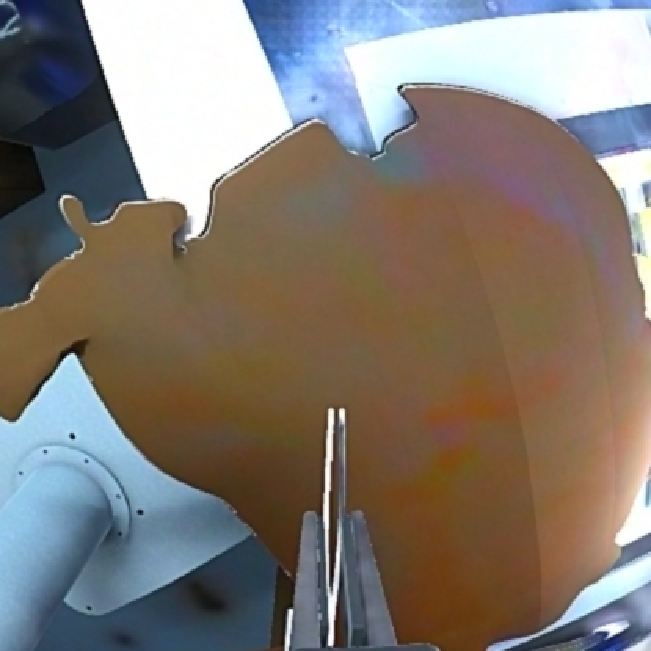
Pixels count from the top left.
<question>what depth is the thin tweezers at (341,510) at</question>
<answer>148 mm.</answer>
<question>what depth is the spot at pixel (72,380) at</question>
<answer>742 mm.</answer>
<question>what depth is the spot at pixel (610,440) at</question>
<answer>322 mm.</answer>
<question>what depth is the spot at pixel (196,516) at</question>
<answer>803 mm.</answer>
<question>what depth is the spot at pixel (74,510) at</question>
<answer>677 mm.</answer>
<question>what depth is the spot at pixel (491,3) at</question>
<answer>296 mm.</answer>
